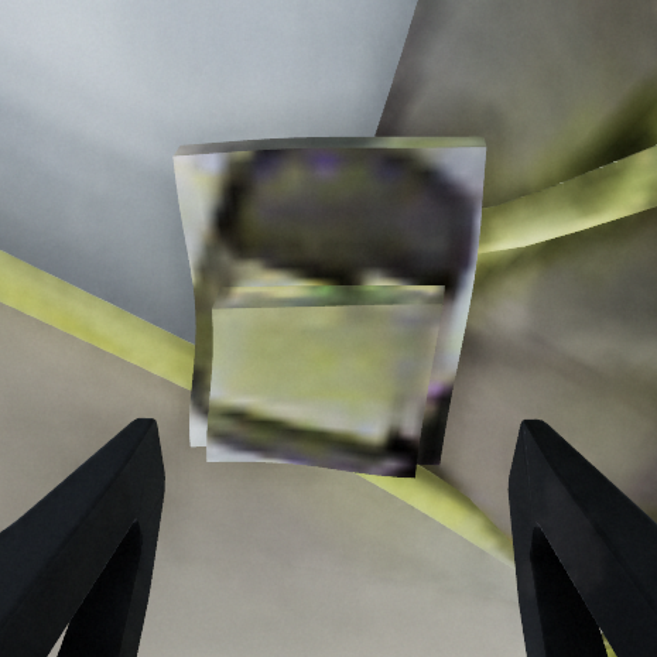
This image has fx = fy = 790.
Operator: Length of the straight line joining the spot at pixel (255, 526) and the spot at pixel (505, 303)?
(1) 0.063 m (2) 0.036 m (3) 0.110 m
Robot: (1)
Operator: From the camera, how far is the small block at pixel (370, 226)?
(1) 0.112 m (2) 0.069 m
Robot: (1)
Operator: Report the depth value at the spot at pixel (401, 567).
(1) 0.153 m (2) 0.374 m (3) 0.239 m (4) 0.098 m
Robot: (1)
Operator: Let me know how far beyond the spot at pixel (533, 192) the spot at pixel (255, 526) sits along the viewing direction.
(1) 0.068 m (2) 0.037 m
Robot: (2)
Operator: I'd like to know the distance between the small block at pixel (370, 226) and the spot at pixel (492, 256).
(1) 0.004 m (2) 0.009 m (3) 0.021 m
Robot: (3)
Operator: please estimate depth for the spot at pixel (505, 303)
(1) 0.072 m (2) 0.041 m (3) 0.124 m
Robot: (3)
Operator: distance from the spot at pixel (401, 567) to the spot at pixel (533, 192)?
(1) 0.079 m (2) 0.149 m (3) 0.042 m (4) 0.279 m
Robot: (1)
